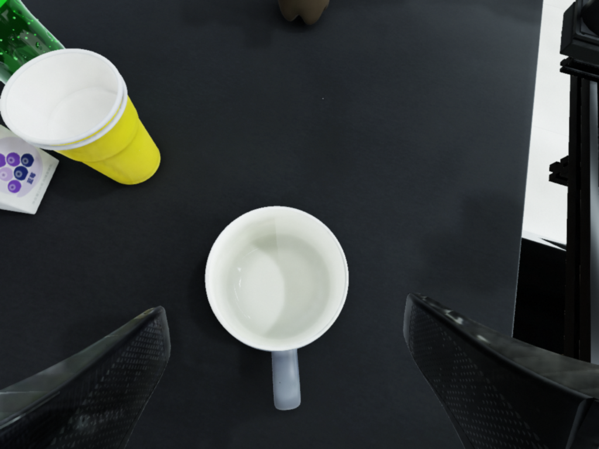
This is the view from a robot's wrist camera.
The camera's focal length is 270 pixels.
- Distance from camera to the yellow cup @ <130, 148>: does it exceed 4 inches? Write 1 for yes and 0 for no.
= 1
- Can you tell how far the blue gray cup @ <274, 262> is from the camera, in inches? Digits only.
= 9.3
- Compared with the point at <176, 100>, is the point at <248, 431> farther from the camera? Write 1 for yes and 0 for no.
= 0
